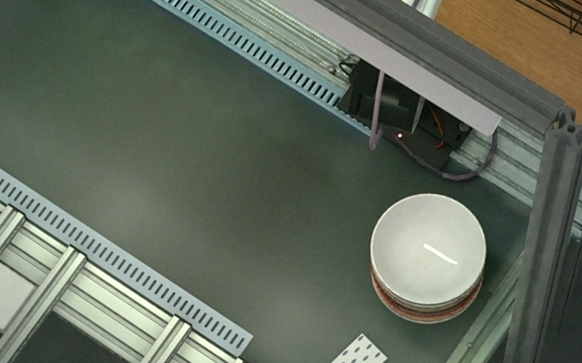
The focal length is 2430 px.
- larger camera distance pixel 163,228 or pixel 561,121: pixel 163,228
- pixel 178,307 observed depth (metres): 3.54
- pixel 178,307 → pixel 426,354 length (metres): 0.37
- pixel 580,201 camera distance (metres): 3.57
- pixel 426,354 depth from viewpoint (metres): 3.50
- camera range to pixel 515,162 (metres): 3.59
